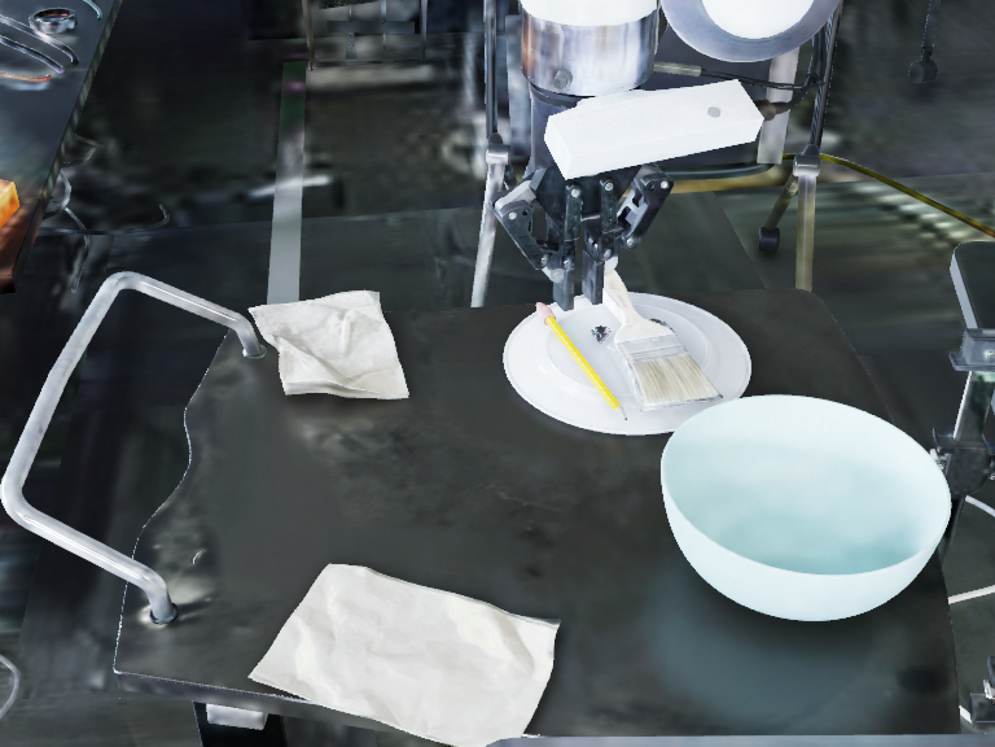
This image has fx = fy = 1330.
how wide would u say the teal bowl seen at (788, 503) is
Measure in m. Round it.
0.17m
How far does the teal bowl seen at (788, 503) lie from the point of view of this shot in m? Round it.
0.89m
